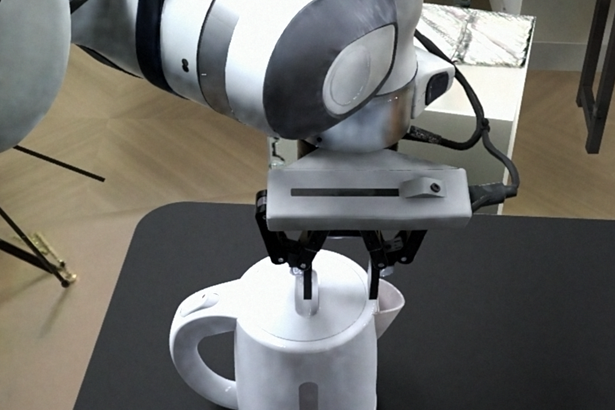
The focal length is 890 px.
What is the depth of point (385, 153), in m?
0.607
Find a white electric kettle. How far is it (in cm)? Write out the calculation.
Pixel: (291, 366)
Edge pixels: (173, 321), (376, 374)
Apparent span = √((376 − 173)² + (374 − 321)²) = 210 px
Actual span ≈ 18.3 cm
Distance = focal length × actual span ÷ apparent span = 890 × 18.3 ÷ 210 = 77.6 cm
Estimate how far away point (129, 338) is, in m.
0.910
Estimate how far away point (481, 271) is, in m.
1.022
